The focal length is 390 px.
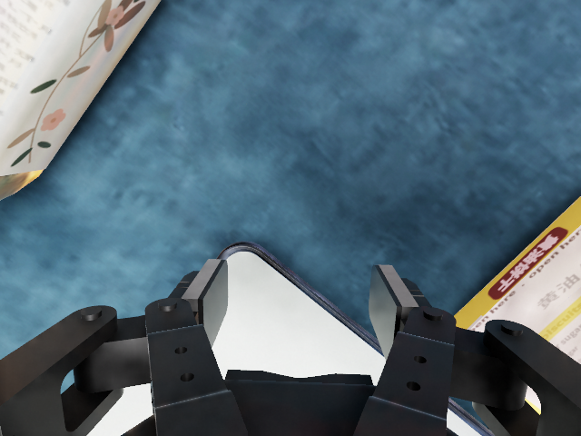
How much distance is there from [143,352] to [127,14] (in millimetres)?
128

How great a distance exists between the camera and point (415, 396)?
0.068 metres

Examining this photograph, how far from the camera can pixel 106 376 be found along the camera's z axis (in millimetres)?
101

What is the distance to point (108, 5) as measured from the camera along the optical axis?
5.47 inches

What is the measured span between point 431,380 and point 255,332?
0.464ft

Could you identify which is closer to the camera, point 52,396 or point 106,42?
point 52,396

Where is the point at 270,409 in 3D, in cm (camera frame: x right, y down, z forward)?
(-0.4, 3.5, 7.2)

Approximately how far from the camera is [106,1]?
136mm

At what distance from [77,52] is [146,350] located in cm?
11.1

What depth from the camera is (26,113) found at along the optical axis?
0.467 ft

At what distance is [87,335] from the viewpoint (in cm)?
9.2

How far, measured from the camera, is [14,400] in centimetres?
7.3

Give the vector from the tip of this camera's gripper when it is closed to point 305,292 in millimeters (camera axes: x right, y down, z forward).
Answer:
(4, 11, 46)

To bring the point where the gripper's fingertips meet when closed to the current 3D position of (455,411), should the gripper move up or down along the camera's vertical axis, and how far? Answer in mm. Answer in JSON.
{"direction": "down", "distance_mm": 77}

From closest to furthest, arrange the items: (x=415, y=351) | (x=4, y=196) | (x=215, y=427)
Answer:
(x=215, y=427)
(x=415, y=351)
(x=4, y=196)

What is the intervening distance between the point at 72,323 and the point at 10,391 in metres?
0.025

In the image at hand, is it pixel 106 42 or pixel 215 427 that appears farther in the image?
pixel 106 42

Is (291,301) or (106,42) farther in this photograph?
(291,301)

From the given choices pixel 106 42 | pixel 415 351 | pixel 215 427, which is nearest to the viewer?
pixel 215 427

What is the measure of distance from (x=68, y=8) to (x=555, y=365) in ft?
0.555

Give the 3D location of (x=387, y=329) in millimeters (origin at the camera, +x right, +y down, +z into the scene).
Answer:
(31, 35, 124)

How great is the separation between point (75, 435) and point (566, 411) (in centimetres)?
10.5

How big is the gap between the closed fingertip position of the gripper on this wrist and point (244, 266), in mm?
52

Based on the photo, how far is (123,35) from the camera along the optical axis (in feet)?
0.529

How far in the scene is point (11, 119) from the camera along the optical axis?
0.451 ft

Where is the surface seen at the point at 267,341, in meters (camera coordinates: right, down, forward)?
(-0.012, 0.065, 0.204)

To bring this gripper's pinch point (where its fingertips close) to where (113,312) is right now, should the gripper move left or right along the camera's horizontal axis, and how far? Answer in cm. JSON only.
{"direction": "left", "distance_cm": 5.0}
